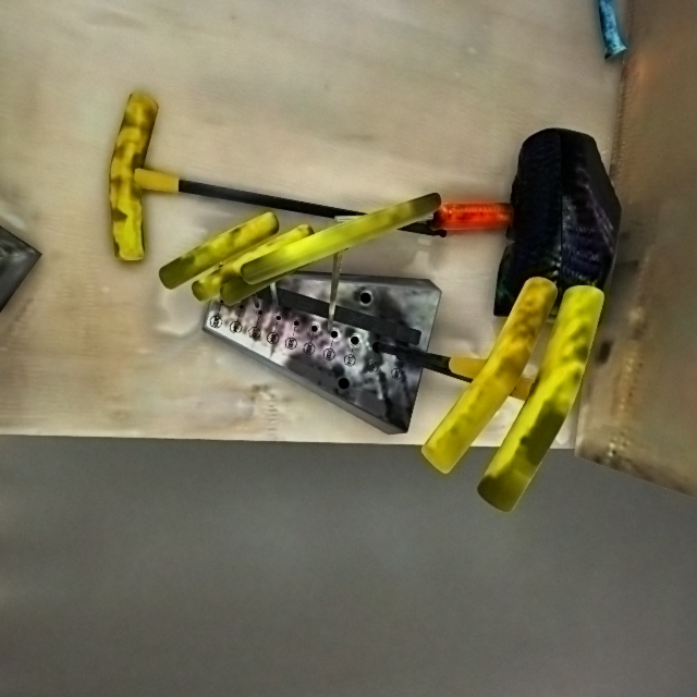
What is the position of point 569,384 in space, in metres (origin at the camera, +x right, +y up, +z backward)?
(0.109, -0.018, -0.204)

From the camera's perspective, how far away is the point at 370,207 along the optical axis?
38.9 cm

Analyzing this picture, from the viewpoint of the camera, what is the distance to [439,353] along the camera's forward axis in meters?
0.417

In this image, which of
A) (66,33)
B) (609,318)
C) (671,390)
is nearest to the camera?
(66,33)

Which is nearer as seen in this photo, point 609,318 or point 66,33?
point 66,33

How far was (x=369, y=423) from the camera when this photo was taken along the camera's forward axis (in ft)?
1.288

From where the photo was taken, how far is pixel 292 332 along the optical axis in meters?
0.352

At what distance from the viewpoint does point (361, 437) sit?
39.7cm

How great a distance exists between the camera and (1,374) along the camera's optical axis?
312 mm

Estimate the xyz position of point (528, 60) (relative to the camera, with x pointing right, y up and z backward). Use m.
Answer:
(0.188, 0.300, -0.430)

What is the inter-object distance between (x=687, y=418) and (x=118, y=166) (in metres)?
0.519

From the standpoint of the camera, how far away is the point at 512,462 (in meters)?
0.204

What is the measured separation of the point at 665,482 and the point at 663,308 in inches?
6.34

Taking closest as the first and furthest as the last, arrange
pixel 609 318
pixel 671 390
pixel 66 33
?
pixel 66 33 < pixel 671 390 < pixel 609 318

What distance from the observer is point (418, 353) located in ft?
0.997

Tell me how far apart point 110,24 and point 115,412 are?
304 mm

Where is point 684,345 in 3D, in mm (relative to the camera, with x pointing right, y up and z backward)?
(302, 2, -371)

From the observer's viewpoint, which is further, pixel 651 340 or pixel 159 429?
pixel 651 340

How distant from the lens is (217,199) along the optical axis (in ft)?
1.147

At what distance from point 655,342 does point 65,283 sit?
1.710ft

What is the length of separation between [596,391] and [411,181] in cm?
30.1

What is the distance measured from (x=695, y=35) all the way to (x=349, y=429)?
49.8cm

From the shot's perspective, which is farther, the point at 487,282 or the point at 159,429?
the point at 487,282
